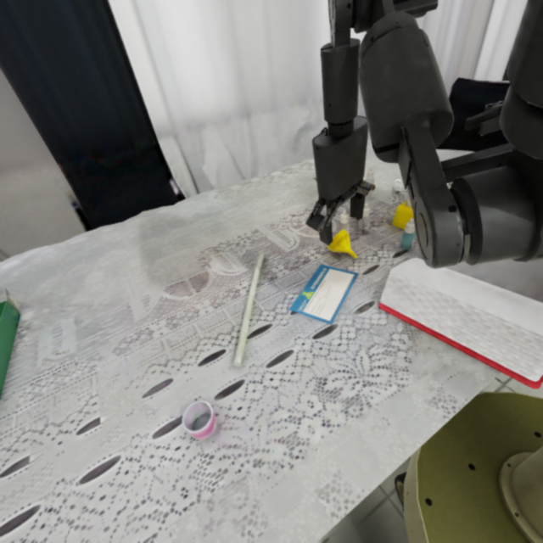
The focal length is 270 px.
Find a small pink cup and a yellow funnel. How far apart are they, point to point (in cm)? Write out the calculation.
Small pink cup: at (197, 415), depth ~ 35.5 cm
Yellow funnel: at (340, 238), depth ~ 56.6 cm
Gap across the image ~ 34.9 cm
Depth gap = 56.6 - 35.5 = 21.1 cm
Straight-line distance = sqrt(gap across the image**2 + depth gap**2) = sqrt(34.9**2 + 21.1**2) = 40.8 cm
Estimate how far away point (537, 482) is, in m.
0.49
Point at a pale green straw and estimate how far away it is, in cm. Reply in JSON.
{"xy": [239, 355], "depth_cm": 41.3}
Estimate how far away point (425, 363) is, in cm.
37.8
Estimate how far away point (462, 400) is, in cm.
33.5
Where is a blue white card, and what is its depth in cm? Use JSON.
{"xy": [333, 290], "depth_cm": 51.0}
